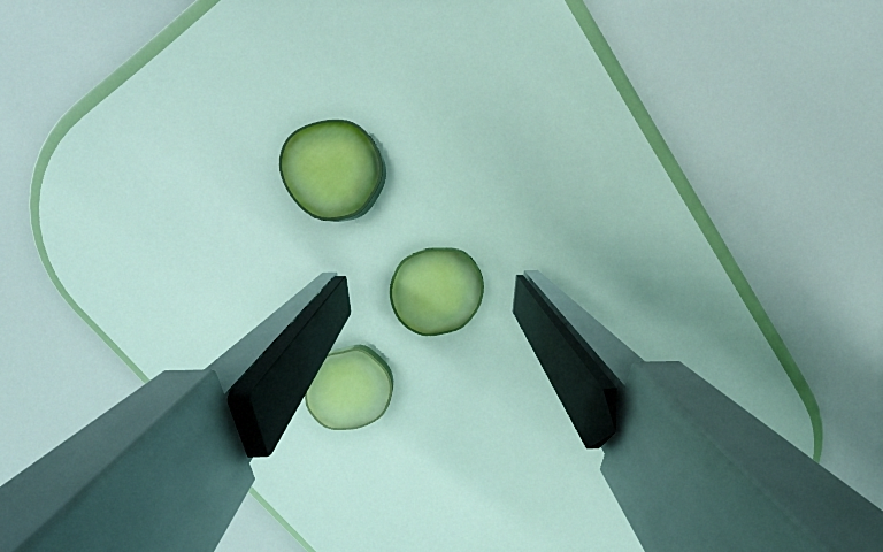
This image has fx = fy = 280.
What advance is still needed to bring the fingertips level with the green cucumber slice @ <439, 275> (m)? 0.015 m
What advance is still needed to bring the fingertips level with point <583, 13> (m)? 0.041 m
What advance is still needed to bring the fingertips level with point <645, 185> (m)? 0.027 m
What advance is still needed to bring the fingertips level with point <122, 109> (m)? 0.032 m
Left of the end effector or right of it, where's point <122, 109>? left
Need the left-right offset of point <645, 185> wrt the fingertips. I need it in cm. right by 7.6 cm
